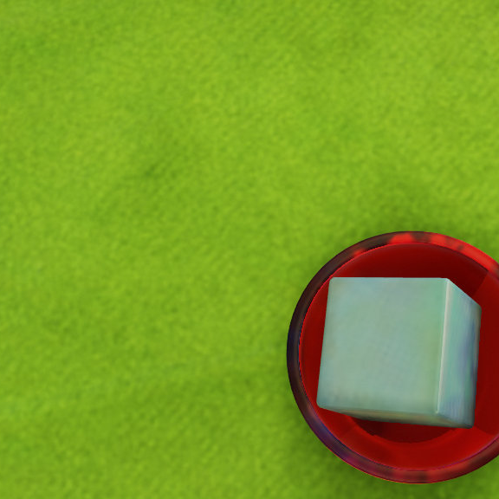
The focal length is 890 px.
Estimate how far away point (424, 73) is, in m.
0.212
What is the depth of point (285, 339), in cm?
19.5
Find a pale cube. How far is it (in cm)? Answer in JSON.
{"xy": [410, 376], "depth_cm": 15.4}
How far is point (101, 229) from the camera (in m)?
0.206
